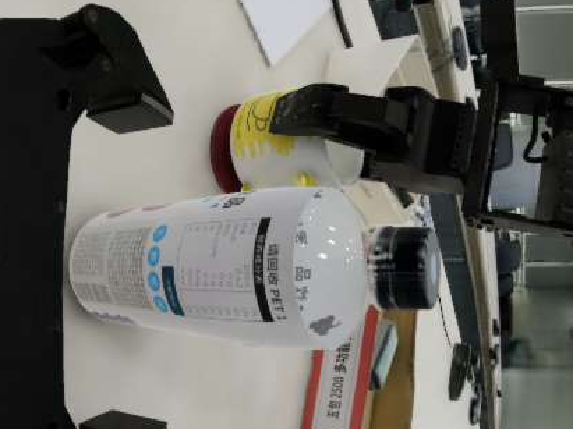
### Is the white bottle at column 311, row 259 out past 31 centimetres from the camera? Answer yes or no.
no

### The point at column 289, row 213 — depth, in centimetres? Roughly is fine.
14 centimetres

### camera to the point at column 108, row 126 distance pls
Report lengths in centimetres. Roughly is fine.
15 centimetres

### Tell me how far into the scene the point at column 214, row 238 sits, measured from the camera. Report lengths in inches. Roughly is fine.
6 inches

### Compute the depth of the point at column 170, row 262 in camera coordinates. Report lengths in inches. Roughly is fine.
6 inches

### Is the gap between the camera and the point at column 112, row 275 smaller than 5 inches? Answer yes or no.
no

